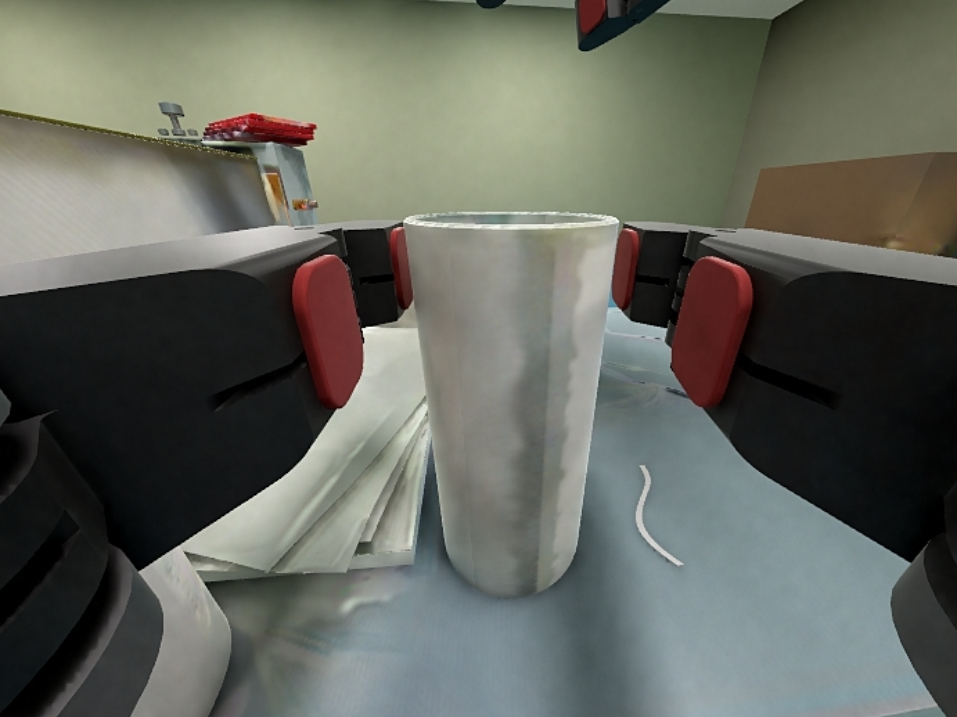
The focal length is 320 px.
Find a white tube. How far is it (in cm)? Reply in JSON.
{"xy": [493, 305], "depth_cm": 9.9}
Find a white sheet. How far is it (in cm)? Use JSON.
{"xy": [340, 543], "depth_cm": 15.3}
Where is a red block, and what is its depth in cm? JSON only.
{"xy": [283, 130], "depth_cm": 38.3}
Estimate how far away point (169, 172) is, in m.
0.272
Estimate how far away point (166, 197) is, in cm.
26.8
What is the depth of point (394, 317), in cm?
13.3
